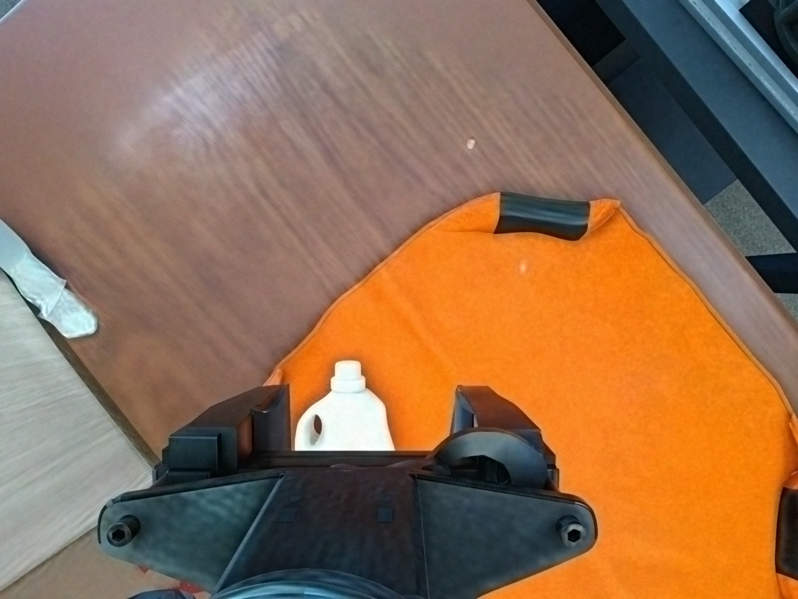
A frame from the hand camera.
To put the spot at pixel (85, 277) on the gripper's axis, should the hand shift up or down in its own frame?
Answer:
up
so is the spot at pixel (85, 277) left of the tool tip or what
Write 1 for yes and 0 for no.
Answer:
1
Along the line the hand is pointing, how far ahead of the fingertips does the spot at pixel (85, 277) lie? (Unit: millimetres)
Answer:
117
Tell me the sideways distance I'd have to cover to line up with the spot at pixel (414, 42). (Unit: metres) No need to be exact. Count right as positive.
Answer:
+0.02
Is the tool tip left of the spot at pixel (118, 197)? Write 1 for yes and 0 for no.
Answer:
0
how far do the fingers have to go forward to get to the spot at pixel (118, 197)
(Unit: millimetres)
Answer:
116
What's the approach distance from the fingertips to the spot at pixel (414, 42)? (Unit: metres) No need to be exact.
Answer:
0.11
